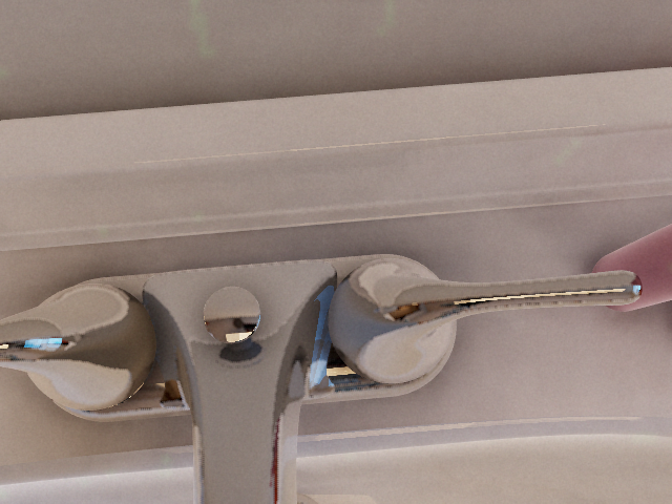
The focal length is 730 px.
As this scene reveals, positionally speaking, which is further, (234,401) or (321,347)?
(321,347)

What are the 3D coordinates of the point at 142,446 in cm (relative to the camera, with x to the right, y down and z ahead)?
(-6.8, 6.9, 25.7)

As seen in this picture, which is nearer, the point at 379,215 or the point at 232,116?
the point at 232,116

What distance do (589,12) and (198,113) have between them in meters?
0.116

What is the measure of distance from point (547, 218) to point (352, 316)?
0.312ft

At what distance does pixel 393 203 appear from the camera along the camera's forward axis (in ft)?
0.876

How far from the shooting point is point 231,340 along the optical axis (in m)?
0.221

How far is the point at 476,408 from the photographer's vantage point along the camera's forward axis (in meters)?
0.261

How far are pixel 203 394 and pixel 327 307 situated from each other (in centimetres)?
5.3

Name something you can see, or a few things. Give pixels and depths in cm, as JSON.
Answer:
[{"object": "faucet handle", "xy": [89, 352], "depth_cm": 21.3}]

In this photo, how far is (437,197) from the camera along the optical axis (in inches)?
10.46

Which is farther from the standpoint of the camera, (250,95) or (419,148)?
(250,95)

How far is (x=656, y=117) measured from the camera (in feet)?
0.714

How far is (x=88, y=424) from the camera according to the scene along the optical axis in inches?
10.19

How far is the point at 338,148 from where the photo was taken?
216mm

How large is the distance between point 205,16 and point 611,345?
0.596 ft

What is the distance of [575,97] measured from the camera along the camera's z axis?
219 millimetres

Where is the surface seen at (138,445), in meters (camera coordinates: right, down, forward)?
(-0.070, 0.068, 0.257)
